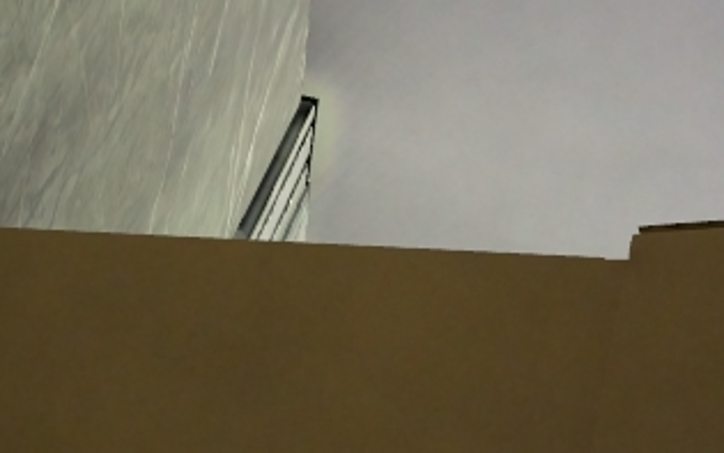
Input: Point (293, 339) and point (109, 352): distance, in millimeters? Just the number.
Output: 26
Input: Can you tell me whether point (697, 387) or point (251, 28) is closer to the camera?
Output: point (697, 387)
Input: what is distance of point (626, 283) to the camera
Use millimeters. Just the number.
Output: 167
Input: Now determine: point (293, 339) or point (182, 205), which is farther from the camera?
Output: point (182, 205)
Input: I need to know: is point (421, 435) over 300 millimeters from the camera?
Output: nope
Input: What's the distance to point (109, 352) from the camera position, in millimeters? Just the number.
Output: 181
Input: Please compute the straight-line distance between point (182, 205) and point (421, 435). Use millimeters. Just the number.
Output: 447
